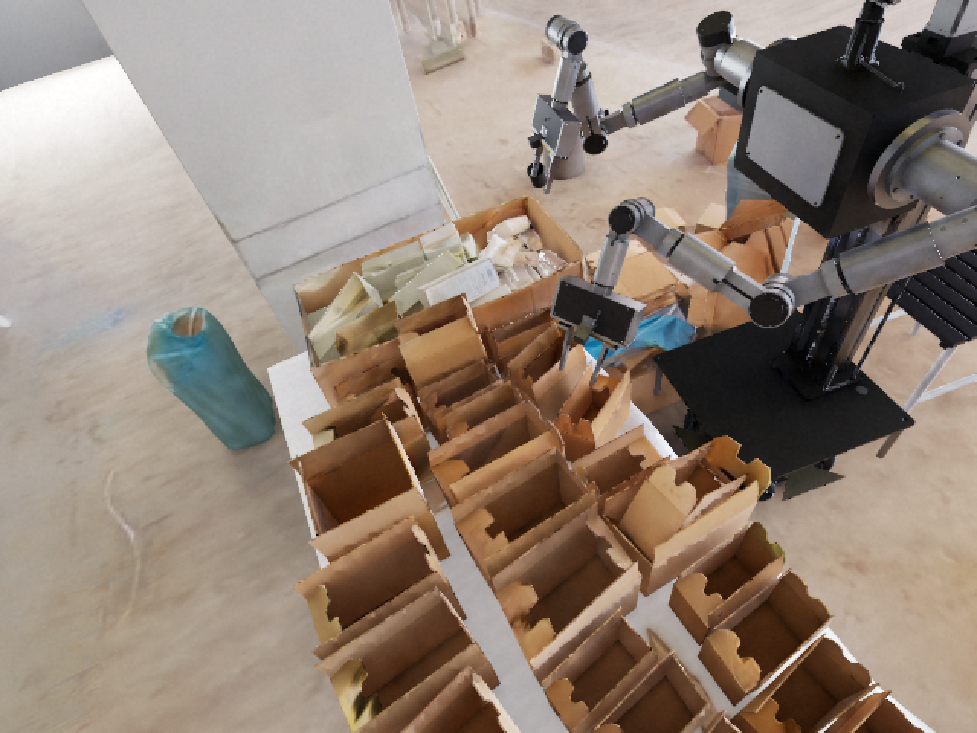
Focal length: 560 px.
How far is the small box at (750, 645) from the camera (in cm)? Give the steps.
True size ≈ 21.1 cm
Edges: (713, 678), (810, 594)
Size in the image = √((810 − 713)² + (678 − 594)²) = 128 px
Distance from the camera = focal length × true size ÷ size in the image = 560 × 21.1 ÷ 128 = 92.3 cm
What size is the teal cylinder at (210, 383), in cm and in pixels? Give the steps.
True size ≈ 59.8 cm
Edges: (163, 314), (253, 445)
Size in the image = √((253 − 163)² + (445 − 314)²) = 159 px
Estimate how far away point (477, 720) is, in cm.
96.3
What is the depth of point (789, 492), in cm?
160.7
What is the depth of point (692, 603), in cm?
92.6
